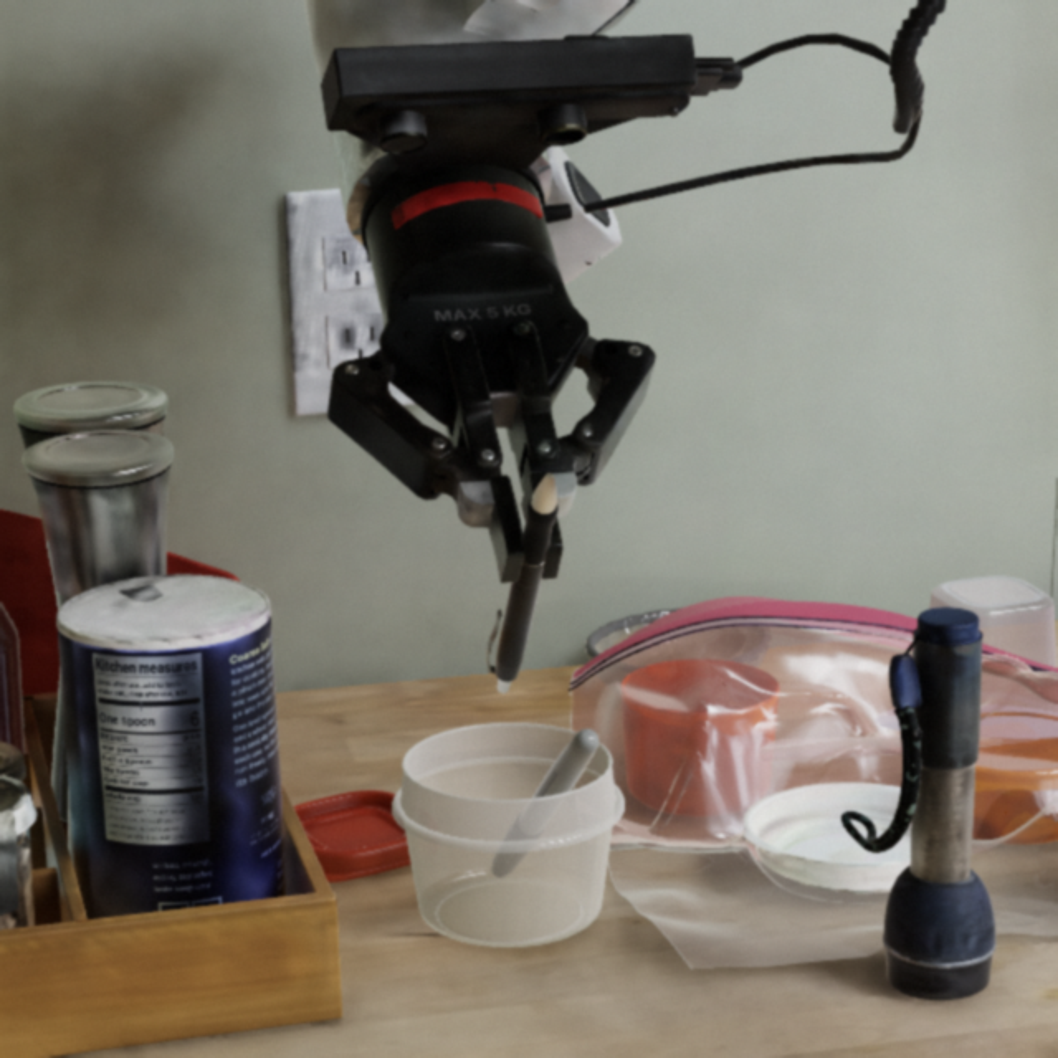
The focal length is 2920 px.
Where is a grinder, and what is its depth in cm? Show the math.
Position in the image: (101, 473)
Endpoints: (46, 525), (168, 494)
Size in pixels = sqrt((168 - 46)^2 + (525 - 494)^2) = 126 px
Real size: about 5.2 cm
Distance from the camera = focal length * real size / size in pixels = 2920 * 5.2 / 126 = 120.5 cm
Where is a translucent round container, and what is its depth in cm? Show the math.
Position in the image: (473, 779)
Endpoints: (406, 834), (611, 834)
Size in pixels = 611 - 406 = 205 px
Real size: about 8.4 cm
Distance from the camera = focal length * real size / size in pixels = 2920 * 8.4 / 205 = 119.6 cm
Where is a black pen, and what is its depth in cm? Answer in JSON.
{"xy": [521, 610], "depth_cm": 112.5}
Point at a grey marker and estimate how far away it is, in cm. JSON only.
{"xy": [567, 772], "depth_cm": 115.9}
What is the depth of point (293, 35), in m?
1.395
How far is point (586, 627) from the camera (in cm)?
152.1
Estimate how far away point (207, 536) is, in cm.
145.7
